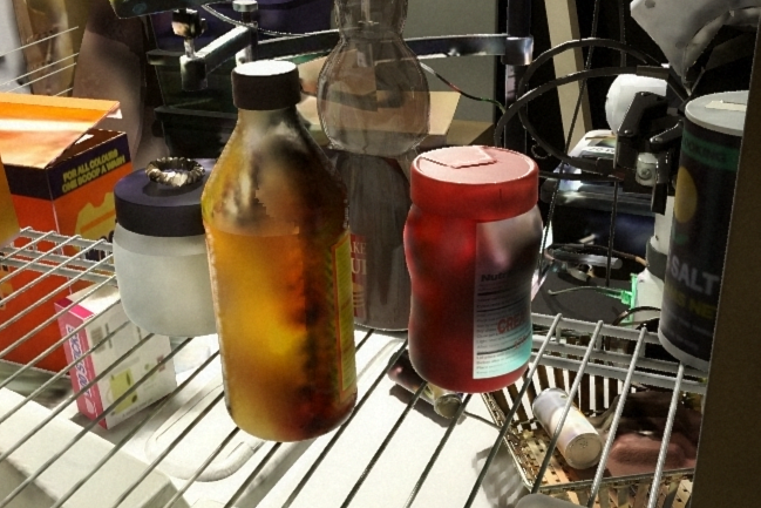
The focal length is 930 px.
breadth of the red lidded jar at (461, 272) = 61 millimetres
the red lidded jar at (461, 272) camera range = 449 millimetres
